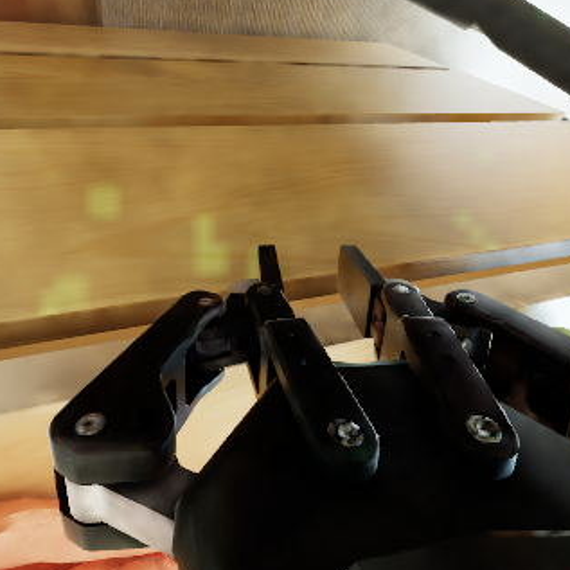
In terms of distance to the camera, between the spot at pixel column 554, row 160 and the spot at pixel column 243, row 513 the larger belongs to the spot at pixel column 554, row 160.
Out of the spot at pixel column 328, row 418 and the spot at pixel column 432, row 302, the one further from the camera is the spot at pixel column 432, row 302.
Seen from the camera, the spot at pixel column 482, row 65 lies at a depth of 99.3 cm.
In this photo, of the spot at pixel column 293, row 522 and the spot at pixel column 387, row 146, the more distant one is the spot at pixel column 387, row 146.
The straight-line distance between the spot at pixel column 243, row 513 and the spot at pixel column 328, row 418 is 2.1 cm.
